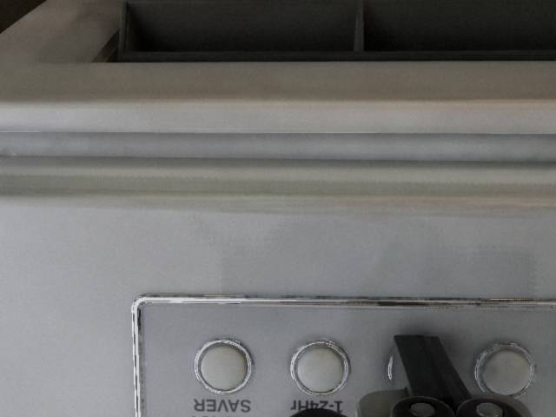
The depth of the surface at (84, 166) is 7 inches.
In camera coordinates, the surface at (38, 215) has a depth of 6 inches.
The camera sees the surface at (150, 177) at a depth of 7 inches.
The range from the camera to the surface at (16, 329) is 7 inches.
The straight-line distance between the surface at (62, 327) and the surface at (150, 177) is 2 inches.
